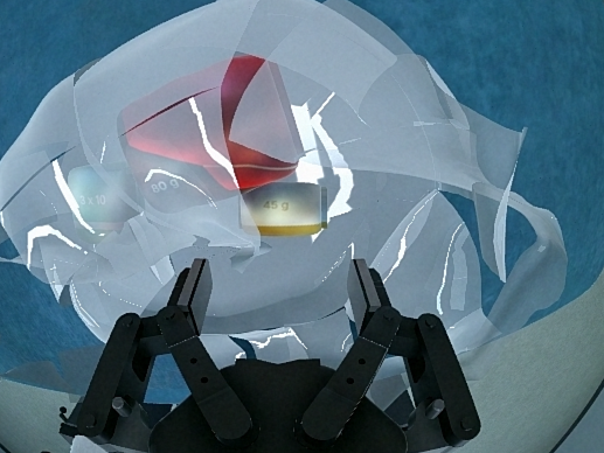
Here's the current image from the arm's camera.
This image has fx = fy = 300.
Question: Range to the surface at column 96, row 432?
Answer: The depth of the surface at column 96, row 432 is 0.062 metres.

Question: Give me the range from the camera to the surface at column 318, row 410.
Answer: Relative to the camera, the surface at column 318, row 410 sits at a depth of 0.075 metres.

Question: Say the depth of the surface at column 282, row 168.
Answer: From the viewpoint of this photo, the surface at column 282, row 168 is 0.164 metres away.

Question: Not the pixel distance, the real one: how far is the surface at column 278, row 448 from the surface at column 451, row 447?
Answer: From the surface at column 278, row 448 to the surface at column 451, row 447 it is 0.059 metres.

Question: camera to the surface at column 278, row 448 distance pls
Answer: The surface at column 278, row 448 appears at a camera distance of 0.070 metres.

Question: I'd like the distance from the camera to the surface at column 341, row 416.
Answer: The estimated depth of the surface at column 341, row 416 from the camera is 0.073 metres.

